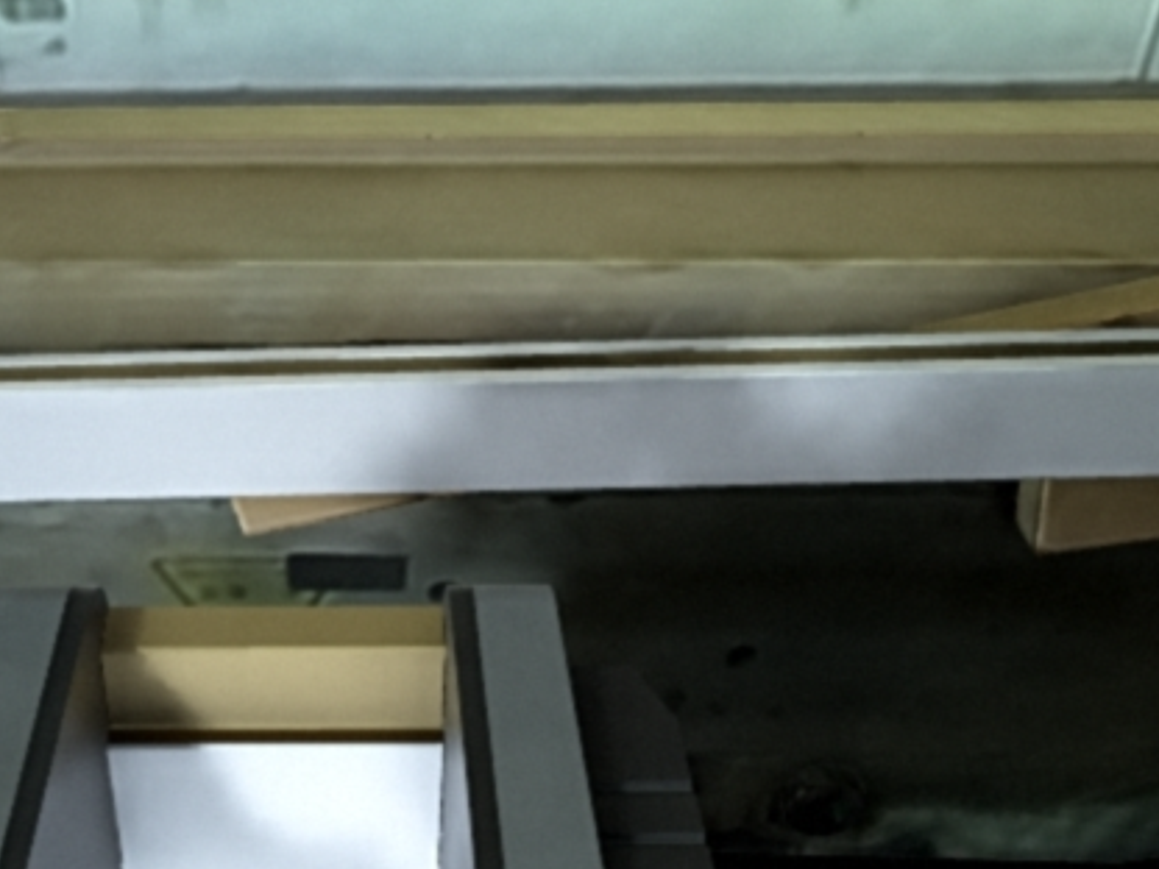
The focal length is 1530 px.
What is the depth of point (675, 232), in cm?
29.0
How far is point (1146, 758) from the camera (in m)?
0.411
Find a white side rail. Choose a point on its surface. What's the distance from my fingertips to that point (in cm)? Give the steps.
Where the fingertips would meet: at (274, 757), depth ≈ 10.1 cm
White side rail: at (1110, 430), depth ≈ 27.2 cm
Forward = object depth - fingertip depth = 27.2 - 10.1 = 17.1 cm
Right of the fingertips ≈ 13.9 cm
Down from the fingertips ≈ -4.2 cm
Distance = sqrt(forward^2 + right^2 + down^2) = sqrt(17.1^2 + 13.9^2 + (-4.2)^2) = 22.4 cm
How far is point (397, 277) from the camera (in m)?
0.282
